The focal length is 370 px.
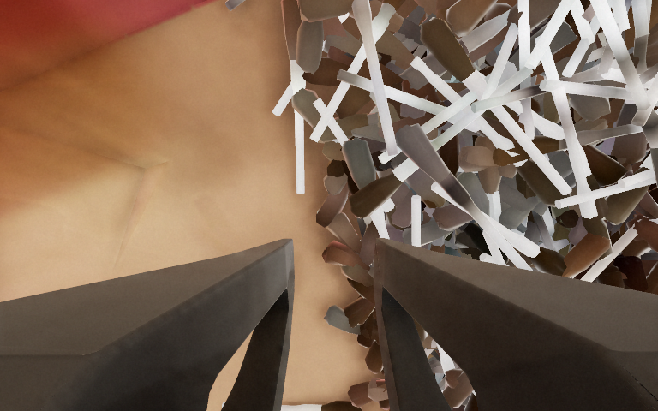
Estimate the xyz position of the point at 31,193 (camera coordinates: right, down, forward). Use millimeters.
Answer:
(-99, -4, 123)

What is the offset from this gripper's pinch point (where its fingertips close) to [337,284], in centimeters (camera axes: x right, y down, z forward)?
(0.2, 1.4, 3.8)

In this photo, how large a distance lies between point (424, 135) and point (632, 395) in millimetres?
81

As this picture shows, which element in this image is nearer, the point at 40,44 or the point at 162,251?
the point at 40,44

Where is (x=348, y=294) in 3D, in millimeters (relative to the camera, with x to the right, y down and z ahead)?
(7, 33, 136)

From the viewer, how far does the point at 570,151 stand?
0.097 metres

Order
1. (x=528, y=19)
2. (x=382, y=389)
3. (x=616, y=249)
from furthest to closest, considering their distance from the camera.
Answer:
(x=382, y=389) > (x=616, y=249) > (x=528, y=19)

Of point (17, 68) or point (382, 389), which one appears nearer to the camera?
point (17, 68)

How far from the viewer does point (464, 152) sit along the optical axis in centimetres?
10.3

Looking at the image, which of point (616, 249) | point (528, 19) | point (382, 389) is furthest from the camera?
point (382, 389)

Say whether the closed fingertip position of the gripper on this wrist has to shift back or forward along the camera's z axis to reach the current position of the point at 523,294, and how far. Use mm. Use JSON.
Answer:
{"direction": "back", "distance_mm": 64}

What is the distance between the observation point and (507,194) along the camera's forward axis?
107 mm

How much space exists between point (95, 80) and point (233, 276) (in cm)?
10.2

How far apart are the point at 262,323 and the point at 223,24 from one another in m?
0.084

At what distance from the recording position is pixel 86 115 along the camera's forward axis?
114 mm

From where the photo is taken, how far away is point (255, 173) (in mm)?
121

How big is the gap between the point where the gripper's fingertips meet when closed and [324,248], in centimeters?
3.4

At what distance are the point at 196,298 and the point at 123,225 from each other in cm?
11.4

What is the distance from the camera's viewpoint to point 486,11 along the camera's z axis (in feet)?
0.290

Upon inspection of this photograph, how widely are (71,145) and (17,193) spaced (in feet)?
0.082

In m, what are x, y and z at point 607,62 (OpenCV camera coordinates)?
(0.066, -0.034, 0.087)

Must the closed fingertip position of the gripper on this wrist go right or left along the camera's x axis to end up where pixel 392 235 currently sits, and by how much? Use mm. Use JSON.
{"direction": "right", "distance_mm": 19}

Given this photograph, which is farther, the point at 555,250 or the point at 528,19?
the point at 555,250

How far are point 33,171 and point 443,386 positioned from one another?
0.538ft

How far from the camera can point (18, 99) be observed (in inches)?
4.46

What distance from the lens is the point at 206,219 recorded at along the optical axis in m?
0.126

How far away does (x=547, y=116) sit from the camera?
0.102 meters
